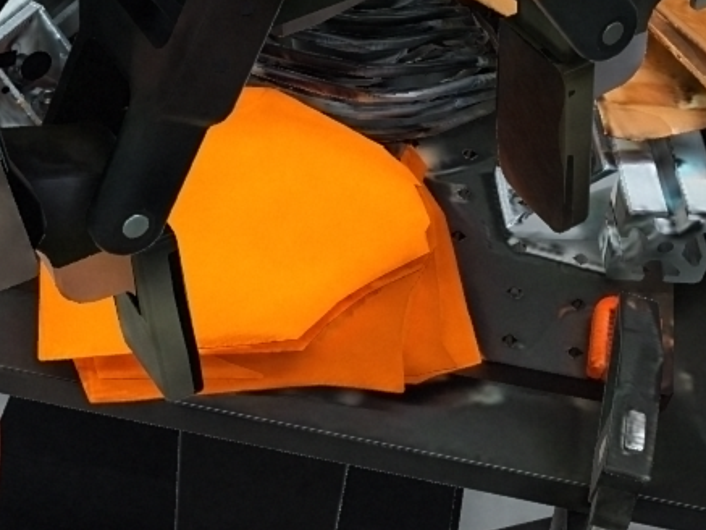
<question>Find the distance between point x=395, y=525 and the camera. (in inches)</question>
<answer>44.7 inches</answer>
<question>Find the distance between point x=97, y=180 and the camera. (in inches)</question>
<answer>8.7 inches</answer>
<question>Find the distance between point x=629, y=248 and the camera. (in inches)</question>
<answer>23.8 inches</answer>
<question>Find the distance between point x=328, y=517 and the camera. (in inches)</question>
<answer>28.7 inches</answer>
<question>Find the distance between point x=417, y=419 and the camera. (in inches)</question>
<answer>22.2 inches</answer>
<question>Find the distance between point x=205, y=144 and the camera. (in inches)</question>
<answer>23.6 inches</answer>
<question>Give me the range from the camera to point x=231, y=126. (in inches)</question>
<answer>23.9 inches</answer>
